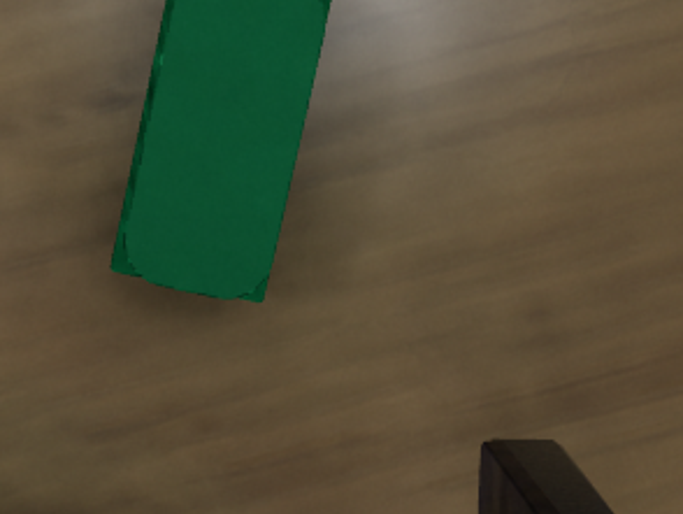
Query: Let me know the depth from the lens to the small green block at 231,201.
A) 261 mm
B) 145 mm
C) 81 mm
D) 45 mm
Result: A) 261 mm
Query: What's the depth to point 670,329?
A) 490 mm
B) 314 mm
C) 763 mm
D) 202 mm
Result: B) 314 mm
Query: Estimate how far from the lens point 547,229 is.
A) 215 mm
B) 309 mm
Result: B) 309 mm
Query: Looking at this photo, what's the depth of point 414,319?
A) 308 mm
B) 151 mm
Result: A) 308 mm
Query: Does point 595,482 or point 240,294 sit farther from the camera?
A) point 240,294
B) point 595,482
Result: B) point 595,482
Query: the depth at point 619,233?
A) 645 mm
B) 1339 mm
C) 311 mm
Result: C) 311 mm
